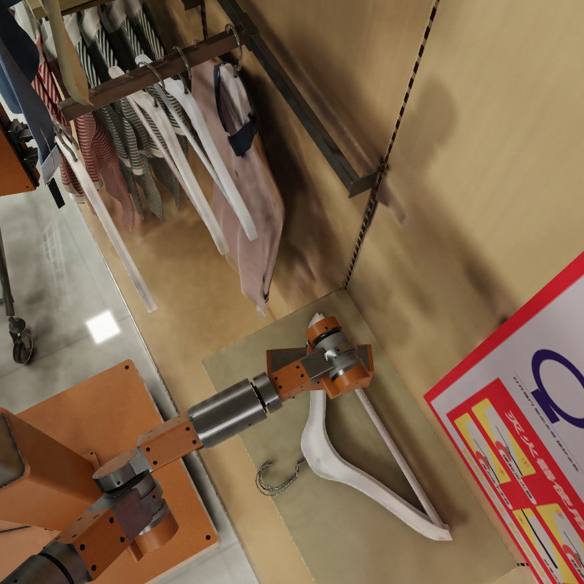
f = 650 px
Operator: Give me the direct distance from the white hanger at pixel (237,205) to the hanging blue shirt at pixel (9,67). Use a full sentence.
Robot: Between the white hanger at pixel (237,205) and the hanging blue shirt at pixel (9,67), the distance is 529 mm.
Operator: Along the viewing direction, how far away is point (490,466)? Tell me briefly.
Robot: The scene depth at point (490,466) is 1028 mm.
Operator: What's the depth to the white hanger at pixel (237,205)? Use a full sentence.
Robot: The white hanger at pixel (237,205) appears at a camera distance of 1110 mm.
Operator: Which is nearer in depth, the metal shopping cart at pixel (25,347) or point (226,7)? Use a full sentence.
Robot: Of point (226,7) and the metal shopping cart at pixel (25,347), the one nearer the lens is point (226,7).
